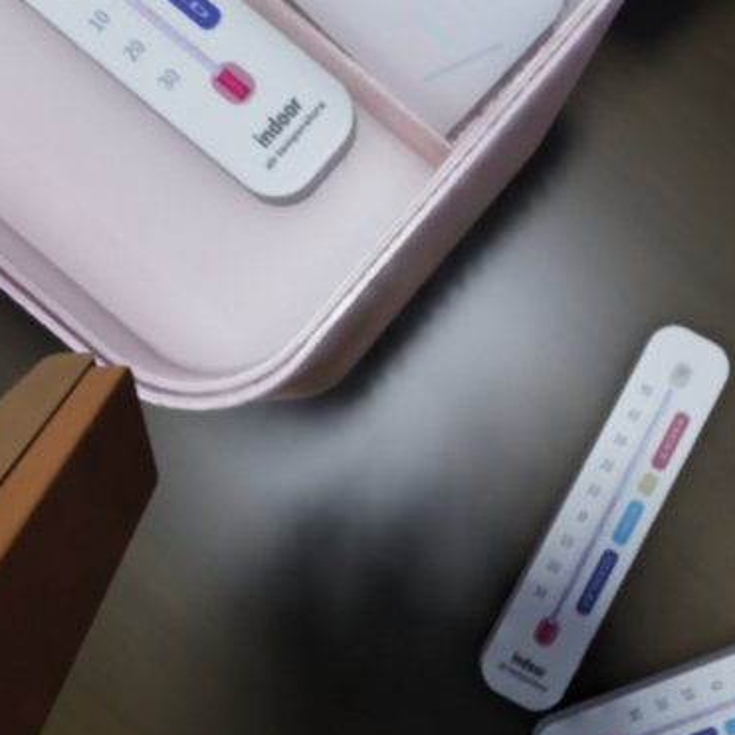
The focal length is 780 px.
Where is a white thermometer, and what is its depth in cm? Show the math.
Pixel: (593, 525)
Endpoints: (508, 698), (699, 335)
Span in pixels = √((699 − 508)² + (698 − 335)²) = 410 px
Actual span ≈ 14.4 cm
Depth = focal length × actual span / span in pixels = 780 × 14.4 / 410 = 27.4 cm
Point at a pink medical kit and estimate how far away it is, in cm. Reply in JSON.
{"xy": [201, 401], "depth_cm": 14.9}
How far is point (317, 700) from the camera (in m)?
0.276
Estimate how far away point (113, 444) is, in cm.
6.1
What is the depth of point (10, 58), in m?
0.175
